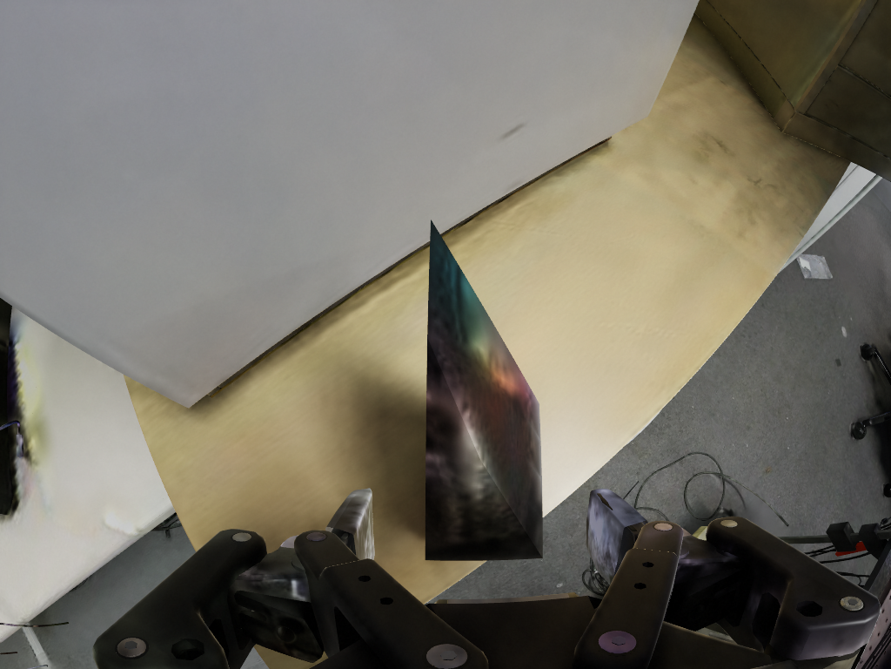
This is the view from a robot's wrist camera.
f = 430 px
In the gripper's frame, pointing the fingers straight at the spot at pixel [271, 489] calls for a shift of 4.4 in left and 0.9 in down.
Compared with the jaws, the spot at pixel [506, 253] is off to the right.
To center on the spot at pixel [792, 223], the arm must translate right.
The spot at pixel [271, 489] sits 5.4 in from the gripper's fingertips.
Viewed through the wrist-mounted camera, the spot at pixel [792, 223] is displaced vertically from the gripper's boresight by 7.0 in up.
